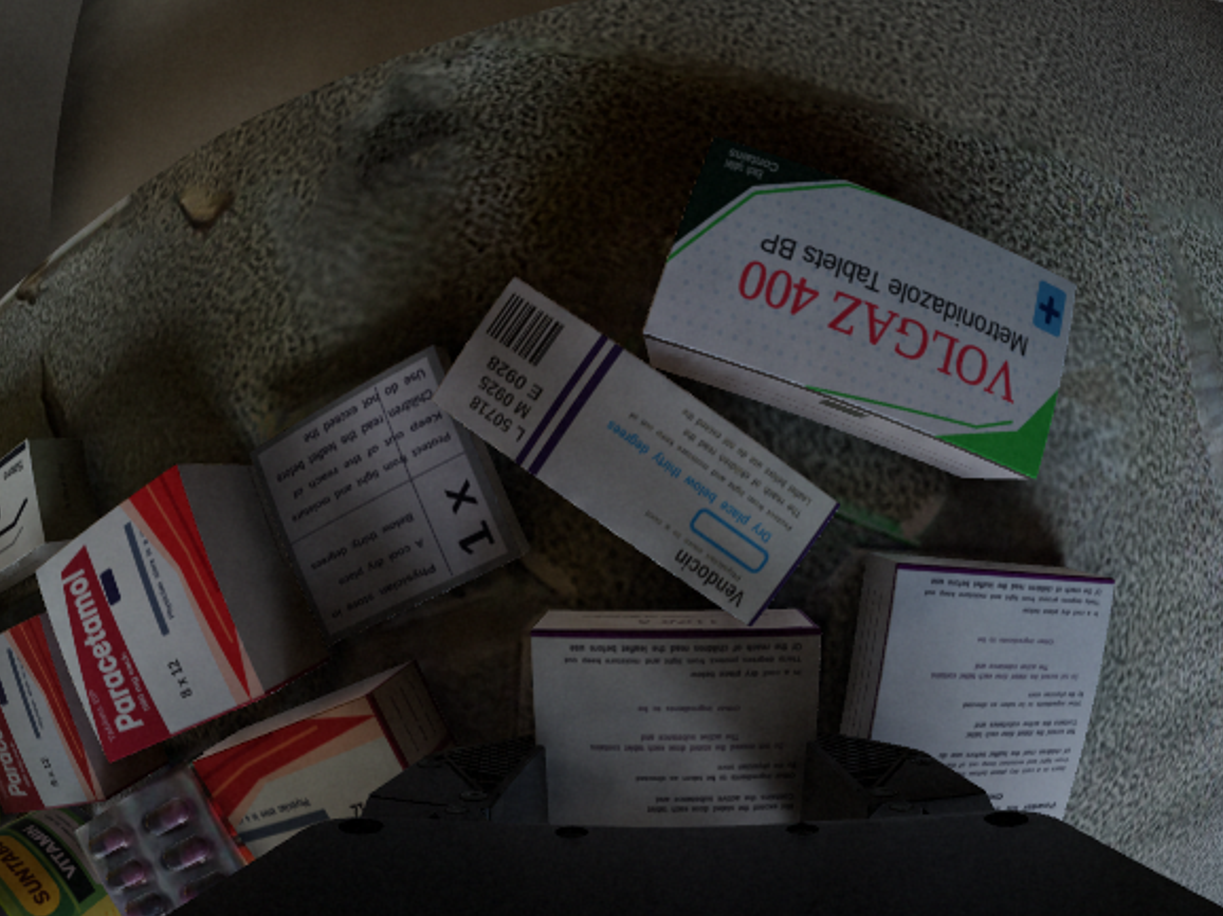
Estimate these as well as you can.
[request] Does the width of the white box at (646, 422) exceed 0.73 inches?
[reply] yep
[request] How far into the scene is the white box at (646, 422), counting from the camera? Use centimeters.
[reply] 15.1 centimeters
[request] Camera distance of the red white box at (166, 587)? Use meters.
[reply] 0.154 meters
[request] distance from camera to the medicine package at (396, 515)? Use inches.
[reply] 7.2 inches
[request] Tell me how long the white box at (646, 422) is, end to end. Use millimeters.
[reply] 96 millimeters
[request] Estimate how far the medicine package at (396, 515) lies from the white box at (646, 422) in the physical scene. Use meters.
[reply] 0.083 meters
